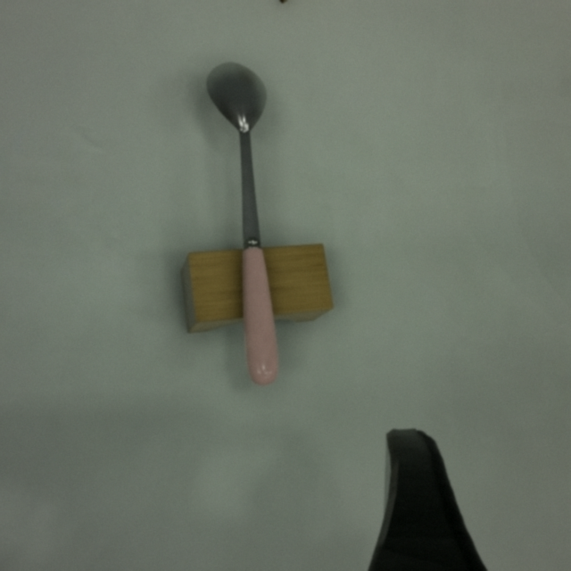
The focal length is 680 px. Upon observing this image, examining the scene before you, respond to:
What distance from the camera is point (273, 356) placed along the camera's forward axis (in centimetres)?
26.4

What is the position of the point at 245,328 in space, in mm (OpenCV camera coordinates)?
(-16, 17, 268)

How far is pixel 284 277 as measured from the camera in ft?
0.93

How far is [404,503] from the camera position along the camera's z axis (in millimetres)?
85

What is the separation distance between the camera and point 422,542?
76 mm

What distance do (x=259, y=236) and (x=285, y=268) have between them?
1.8 cm

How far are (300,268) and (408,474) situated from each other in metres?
0.20

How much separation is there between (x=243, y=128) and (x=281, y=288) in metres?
0.07

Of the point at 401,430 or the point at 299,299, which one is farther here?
the point at 299,299

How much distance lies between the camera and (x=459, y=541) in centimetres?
7.6

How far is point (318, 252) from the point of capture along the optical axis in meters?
0.29

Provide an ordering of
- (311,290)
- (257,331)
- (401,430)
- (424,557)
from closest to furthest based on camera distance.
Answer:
(424,557) < (401,430) < (257,331) < (311,290)

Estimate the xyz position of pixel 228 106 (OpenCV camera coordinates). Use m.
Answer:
(-0.024, -0.076, 0.289)

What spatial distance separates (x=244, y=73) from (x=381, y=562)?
0.26 metres

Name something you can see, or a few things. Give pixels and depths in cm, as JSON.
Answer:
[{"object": "spoon", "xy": [228, 88], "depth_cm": 29.1}]

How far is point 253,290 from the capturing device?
10.65 inches

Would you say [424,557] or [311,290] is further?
[311,290]

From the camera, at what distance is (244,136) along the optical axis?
28.8 cm
